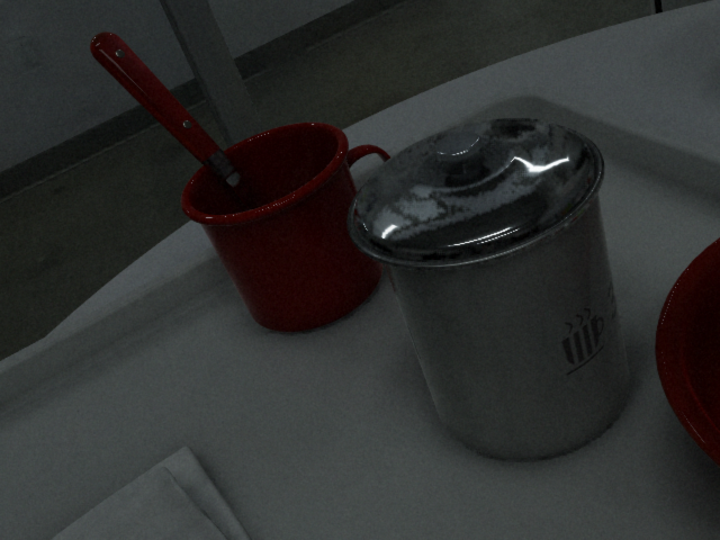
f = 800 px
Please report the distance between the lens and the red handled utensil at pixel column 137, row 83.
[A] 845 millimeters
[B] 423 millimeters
[B] 423 millimeters

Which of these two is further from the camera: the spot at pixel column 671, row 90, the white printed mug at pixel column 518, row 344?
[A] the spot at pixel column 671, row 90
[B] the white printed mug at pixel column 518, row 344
[A] the spot at pixel column 671, row 90

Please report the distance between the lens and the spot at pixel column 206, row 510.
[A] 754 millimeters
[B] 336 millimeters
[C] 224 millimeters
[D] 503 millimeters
[B] 336 millimeters

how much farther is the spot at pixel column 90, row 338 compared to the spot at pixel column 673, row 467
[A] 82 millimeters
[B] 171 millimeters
[B] 171 millimeters

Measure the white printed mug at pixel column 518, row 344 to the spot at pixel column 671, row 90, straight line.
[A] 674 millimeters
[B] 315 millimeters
[B] 315 millimeters

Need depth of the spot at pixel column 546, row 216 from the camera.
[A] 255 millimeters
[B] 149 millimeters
[A] 255 millimeters

